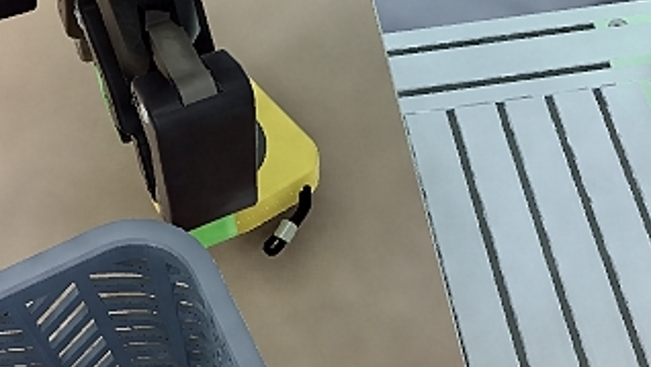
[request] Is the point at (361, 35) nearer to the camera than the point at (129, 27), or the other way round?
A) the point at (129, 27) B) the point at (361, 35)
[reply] A) the point at (129, 27)
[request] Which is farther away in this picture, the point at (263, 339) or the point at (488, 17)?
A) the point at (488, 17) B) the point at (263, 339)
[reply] A) the point at (488, 17)
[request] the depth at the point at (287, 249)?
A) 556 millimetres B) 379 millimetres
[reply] B) 379 millimetres
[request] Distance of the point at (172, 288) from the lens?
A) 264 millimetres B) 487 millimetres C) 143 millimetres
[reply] A) 264 millimetres
